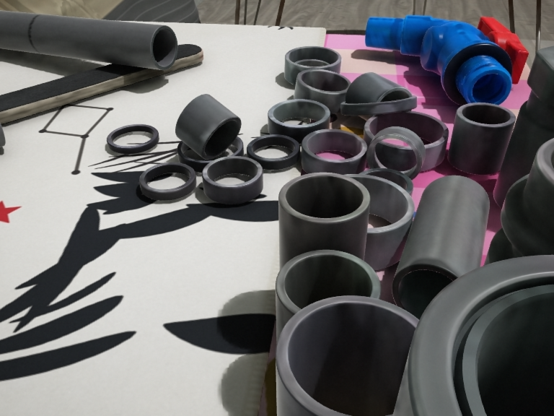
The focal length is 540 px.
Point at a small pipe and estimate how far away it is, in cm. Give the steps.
Pixel: (474, 144)
Opposite edges: (474, 174), (488, 103)
Size in the image = √((488 − 474)² + (174 − 103)²) = 72 px
Physical size ≈ 2.9 cm
Distance = focal length × physical size ÷ size in the image = 540 × 2.9 ÷ 72 = 21.8 cm
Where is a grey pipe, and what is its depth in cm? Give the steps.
Pixel: (143, 46)
Opposite edges: (86, 59), (90, 18)
Size in the image = √((90 − 86)² + (59 − 18)²) = 41 px
Physical size ≈ 2.1 cm
Distance = focal length × physical size ÷ size in the image = 540 × 2.1 ÷ 41 = 27.7 cm
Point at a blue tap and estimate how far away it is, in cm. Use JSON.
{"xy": [469, 63], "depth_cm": 24.4}
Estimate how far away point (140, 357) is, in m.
0.141
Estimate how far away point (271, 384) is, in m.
0.136
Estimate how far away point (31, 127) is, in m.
0.247
